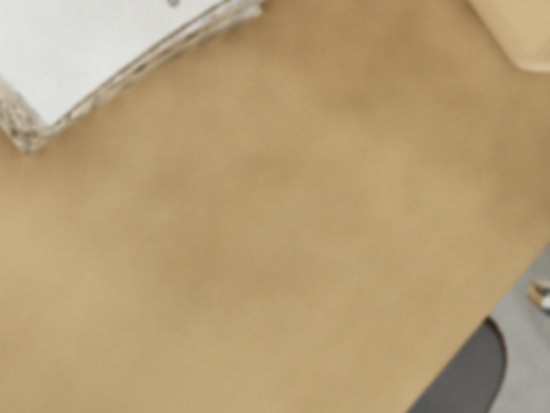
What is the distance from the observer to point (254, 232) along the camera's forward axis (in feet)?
1.447

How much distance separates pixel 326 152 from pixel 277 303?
0.217 ft

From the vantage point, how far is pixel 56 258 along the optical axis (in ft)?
1.328

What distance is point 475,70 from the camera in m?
0.486

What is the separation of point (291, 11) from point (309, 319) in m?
0.128

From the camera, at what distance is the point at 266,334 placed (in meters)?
0.447

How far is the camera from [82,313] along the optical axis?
0.411 metres

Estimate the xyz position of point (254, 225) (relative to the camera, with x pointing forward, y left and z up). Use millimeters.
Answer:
(441, 8, -8)

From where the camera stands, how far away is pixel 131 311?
1.377 feet

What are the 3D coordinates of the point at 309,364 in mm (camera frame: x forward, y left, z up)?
(458, -15, -67)

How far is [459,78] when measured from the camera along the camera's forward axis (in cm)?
48.2

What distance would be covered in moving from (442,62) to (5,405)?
232 millimetres

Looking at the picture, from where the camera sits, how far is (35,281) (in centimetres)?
40.2

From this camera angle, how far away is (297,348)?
455 millimetres

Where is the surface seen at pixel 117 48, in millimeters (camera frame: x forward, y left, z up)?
(385, 55, 55)
